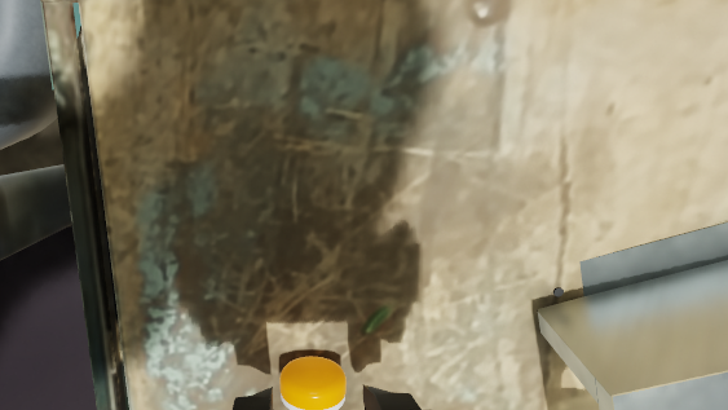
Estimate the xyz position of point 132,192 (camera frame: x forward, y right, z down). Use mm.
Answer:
(211, -93, -6)

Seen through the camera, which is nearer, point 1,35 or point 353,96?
point 353,96

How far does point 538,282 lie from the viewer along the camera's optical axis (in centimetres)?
24.5

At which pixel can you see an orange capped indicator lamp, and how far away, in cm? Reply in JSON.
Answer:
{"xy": [317, 395], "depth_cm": 21.2}

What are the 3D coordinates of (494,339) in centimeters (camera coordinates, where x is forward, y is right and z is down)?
(24.8, 5.3, 5.8)

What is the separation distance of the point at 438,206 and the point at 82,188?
0.147 meters

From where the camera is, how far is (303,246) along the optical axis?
227 mm

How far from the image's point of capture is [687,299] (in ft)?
0.760

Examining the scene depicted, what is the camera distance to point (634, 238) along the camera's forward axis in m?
0.247

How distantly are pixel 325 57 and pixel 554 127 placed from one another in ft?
0.295

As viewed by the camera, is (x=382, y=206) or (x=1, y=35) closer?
(x=382, y=206)

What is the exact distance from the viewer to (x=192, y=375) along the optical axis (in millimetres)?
232

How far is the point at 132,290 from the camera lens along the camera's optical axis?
21.9 centimetres

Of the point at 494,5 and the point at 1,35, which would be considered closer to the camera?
the point at 494,5

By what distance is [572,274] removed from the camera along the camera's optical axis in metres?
0.246

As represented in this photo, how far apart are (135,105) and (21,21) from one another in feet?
1.725

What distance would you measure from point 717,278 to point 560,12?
0.383 ft

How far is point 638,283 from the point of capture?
0.250 m
